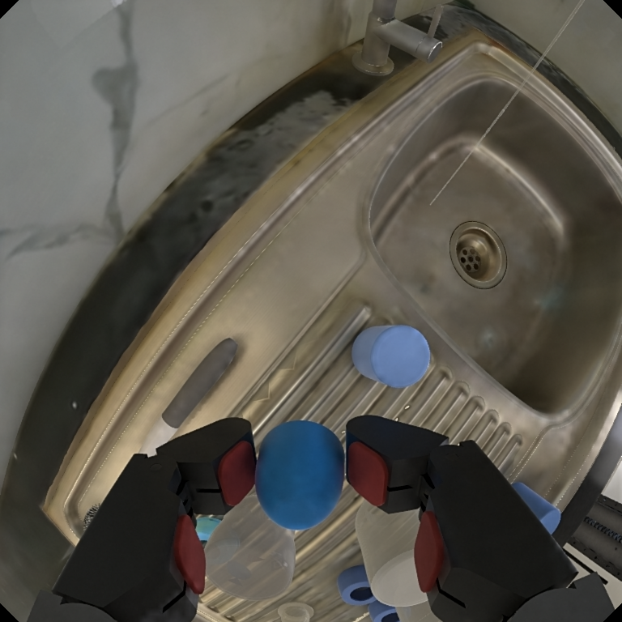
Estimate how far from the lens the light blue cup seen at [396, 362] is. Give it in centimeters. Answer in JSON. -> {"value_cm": 16.2}
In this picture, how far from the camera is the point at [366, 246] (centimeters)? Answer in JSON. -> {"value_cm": 23.8}
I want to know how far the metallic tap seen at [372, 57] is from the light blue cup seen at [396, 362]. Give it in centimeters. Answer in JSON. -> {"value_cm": 29.9}
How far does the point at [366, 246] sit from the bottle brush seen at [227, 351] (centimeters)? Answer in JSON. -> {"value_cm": 13.9}
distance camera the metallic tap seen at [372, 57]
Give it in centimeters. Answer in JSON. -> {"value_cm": 22.0}
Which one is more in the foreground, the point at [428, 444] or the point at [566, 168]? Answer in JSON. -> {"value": "point at [428, 444]"}
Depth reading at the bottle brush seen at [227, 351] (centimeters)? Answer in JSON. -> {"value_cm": 21.0}
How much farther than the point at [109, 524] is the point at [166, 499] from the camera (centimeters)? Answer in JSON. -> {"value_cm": 2.1}
